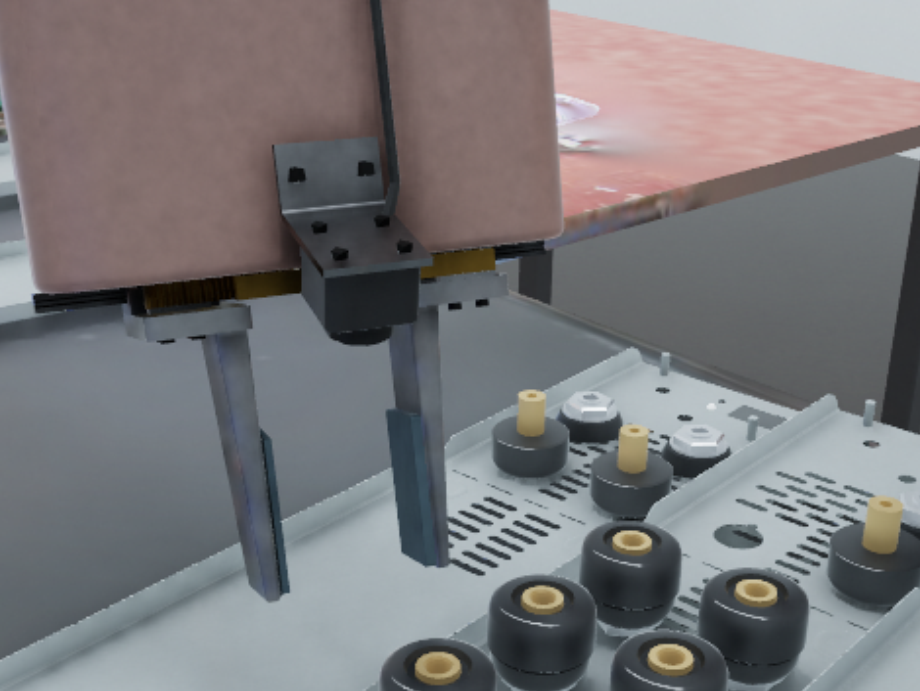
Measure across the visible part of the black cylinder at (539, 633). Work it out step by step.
Physical size ≈ 3.1 cm
Opposite edges: (487, 633), (596, 633)
Size in the image = 596 - 487 = 109 px
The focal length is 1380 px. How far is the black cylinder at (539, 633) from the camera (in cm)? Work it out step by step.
Distance = focal length × physical size / size in the image = 1380 × 3.1 / 109 = 39.2 cm
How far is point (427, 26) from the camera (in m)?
0.356
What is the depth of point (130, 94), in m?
0.330
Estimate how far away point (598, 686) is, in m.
0.415
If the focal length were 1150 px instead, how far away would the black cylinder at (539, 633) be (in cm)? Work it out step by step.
Distance = focal length × physical size / size in the image = 1150 × 3.1 / 109 = 32.7 cm
